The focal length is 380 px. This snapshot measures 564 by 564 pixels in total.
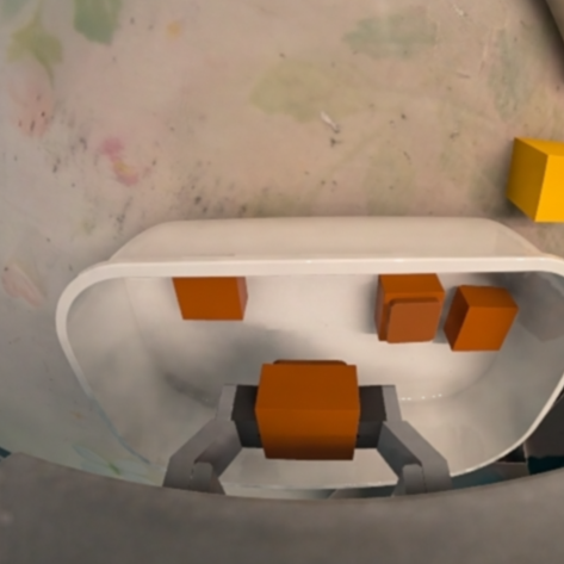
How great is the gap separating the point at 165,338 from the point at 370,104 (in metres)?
0.178

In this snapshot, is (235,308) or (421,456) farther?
(235,308)

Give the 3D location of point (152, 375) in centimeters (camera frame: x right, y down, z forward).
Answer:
(-8.6, 6.1, 23.4)

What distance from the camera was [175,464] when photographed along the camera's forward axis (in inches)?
3.96

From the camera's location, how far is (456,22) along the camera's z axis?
4.81 inches

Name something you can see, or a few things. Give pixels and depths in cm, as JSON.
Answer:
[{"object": "orange toy brick", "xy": [403, 293], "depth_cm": 17.7}]

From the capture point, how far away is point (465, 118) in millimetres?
147

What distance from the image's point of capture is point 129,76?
0.146 meters

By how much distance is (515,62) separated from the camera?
0.128m

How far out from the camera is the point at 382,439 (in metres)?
0.114

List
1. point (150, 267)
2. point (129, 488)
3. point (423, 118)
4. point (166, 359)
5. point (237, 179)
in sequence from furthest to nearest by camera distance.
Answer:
1. point (166, 359)
2. point (237, 179)
3. point (423, 118)
4. point (150, 267)
5. point (129, 488)

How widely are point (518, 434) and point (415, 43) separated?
0.717ft

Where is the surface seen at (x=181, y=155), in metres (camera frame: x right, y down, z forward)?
(-0.048, -0.059, 0.167)

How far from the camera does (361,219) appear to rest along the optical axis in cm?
16.2

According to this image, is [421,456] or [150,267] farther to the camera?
[150,267]

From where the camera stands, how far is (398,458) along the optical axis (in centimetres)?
10.7

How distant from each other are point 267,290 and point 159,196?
7.6 cm

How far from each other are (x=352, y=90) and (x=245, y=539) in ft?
0.537
